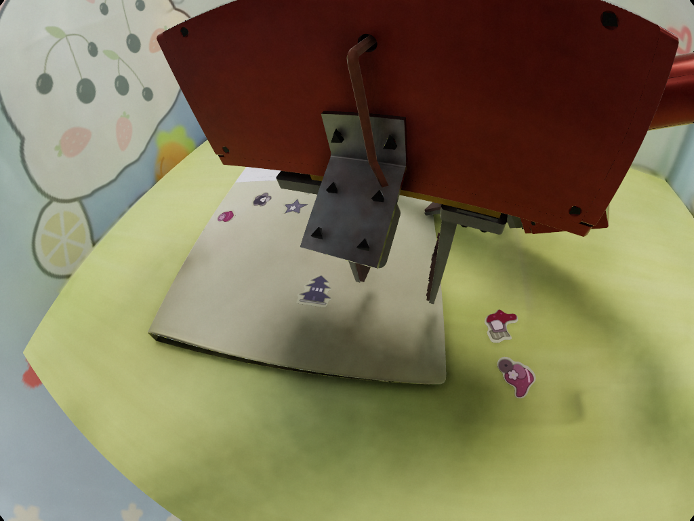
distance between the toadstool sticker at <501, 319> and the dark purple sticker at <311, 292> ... 15.7cm
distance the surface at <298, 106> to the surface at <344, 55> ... 2.7cm
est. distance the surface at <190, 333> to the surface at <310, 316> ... 10.4cm
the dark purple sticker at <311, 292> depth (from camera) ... 23.9cm
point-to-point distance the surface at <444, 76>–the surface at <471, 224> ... 5.9cm
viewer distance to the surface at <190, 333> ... 21.7cm
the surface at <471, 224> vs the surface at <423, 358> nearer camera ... the surface at <471, 224>
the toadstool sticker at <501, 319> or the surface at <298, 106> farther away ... the toadstool sticker at <501, 319>
